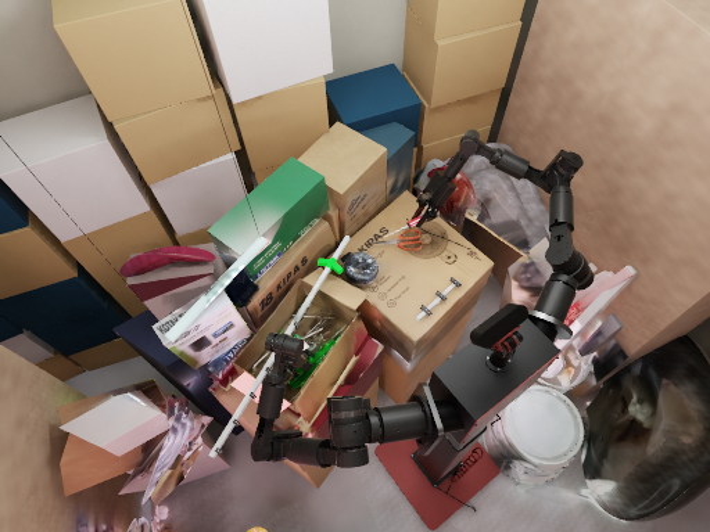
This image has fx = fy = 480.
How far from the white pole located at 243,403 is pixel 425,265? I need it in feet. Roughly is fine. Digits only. 3
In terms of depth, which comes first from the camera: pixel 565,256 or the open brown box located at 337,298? pixel 565,256
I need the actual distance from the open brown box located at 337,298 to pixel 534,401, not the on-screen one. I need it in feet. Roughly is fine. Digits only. 4
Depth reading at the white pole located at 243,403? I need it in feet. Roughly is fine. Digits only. 5
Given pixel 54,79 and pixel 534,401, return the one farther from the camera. pixel 534,401
